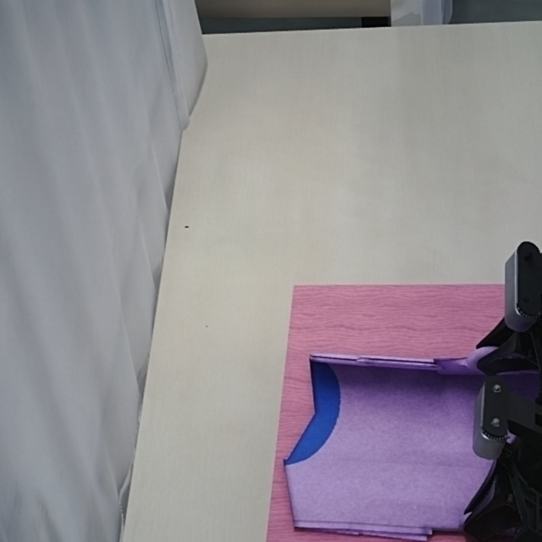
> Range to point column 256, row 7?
2.54 m
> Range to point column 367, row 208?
2.13 m
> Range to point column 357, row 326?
1.82 m
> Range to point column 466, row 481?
1.63 m
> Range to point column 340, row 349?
1.79 m
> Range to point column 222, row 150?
2.24 m
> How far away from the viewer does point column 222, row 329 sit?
1.98 m
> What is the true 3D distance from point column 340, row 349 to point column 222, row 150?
0.53 m
